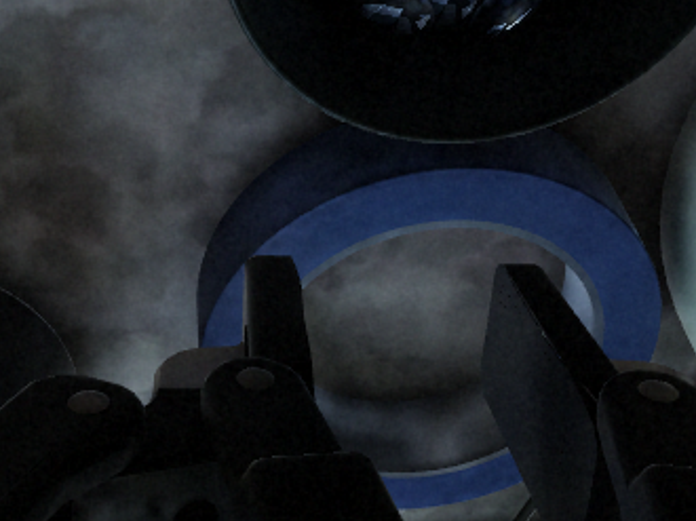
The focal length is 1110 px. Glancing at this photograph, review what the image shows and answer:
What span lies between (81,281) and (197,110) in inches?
2.17

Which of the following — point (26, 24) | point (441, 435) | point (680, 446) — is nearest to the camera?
point (680, 446)

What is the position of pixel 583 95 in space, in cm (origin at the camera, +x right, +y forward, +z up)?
(4.2, 20.5, 3.0)

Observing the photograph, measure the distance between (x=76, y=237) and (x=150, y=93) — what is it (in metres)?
0.04

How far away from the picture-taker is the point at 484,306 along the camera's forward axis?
0.28m

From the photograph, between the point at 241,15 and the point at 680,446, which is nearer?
the point at 680,446

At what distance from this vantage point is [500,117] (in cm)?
20.8

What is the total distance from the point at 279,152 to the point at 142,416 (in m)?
0.14

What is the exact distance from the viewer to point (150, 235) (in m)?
0.26

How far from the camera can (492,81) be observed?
0.22m

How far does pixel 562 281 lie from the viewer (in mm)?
283

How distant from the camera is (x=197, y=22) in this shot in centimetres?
22.5

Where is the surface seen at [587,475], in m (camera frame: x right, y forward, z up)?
(0.028, 0.133, -0.025)

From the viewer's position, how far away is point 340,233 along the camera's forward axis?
23.2 cm

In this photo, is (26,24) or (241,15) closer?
(241,15)

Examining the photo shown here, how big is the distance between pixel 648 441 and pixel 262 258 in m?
0.06

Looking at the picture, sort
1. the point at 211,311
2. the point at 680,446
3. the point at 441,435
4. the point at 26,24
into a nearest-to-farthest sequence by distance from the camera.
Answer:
the point at 680,446, the point at 26,24, the point at 211,311, the point at 441,435

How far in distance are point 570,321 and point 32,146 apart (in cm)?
13.5

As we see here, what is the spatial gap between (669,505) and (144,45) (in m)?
0.16

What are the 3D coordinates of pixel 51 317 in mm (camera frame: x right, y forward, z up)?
(-73, 268, -14)

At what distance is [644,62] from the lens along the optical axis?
0.20m

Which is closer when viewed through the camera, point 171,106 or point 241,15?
point 241,15

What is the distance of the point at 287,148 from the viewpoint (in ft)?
0.81
